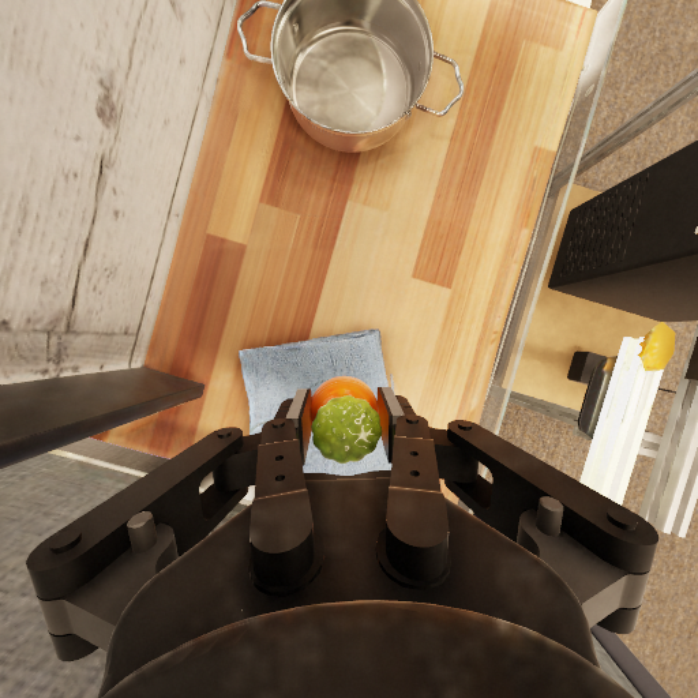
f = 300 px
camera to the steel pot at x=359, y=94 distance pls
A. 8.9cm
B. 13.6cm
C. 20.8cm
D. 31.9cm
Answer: C
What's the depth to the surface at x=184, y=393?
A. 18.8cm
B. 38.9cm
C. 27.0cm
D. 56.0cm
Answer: A
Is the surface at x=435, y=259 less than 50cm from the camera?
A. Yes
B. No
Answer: A
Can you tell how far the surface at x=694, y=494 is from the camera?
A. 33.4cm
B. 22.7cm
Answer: B
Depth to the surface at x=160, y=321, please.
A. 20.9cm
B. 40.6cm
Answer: A
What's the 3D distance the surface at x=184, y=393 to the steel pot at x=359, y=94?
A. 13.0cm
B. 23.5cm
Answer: B
